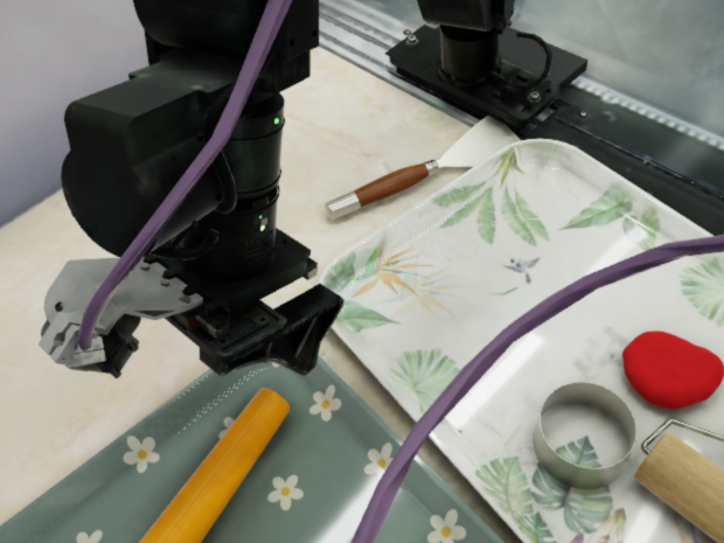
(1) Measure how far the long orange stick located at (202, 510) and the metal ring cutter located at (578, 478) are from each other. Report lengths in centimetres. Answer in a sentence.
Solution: The vector from the long orange stick located at (202, 510) to the metal ring cutter located at (578, 478) has a length of 26.6 cm.
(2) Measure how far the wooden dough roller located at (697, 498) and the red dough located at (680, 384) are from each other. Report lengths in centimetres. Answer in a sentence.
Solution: The vector from the wooden dough roller located at (697, 498) to the red dough located at (680, 384) has a length of 9.2 cm.
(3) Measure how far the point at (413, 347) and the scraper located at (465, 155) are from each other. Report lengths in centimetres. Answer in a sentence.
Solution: The vector from the point at (413, 347) to the scraper located at (465, 155) has a length of 23.5 cm.
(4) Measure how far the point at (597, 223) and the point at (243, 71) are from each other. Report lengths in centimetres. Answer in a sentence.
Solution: The vector from the point at (597, 223) to the point at (243, 71) has a length of 44.2 cm.
